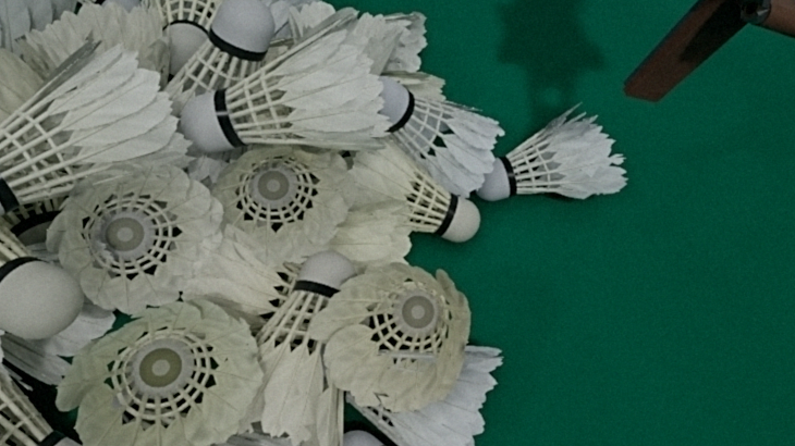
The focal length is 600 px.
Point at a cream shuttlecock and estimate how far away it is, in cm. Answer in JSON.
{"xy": [358, 293], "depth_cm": 26.1}
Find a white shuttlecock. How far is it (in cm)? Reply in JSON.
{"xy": [571, 152], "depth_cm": 36.4}
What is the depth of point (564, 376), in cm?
32.3
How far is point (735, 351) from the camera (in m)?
0.359
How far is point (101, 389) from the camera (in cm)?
21.4
